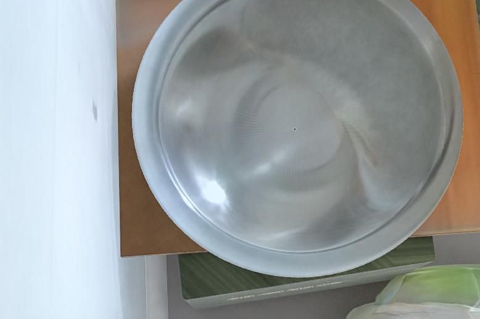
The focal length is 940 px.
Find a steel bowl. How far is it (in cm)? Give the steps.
Pixel: (215, 129)
Endpoints: (181, 1), (413, 232)
Span in the image = sqrt((413 - 181)^2 + (232 - 1)^2) = 327 px
True span ≈ 34.3 cm
Depth = focal length * true span / span in the image = 940 * 34.3 / 327 = 98.6 cm
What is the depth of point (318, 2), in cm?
106.3
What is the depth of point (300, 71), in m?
1.086
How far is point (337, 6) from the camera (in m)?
1.061
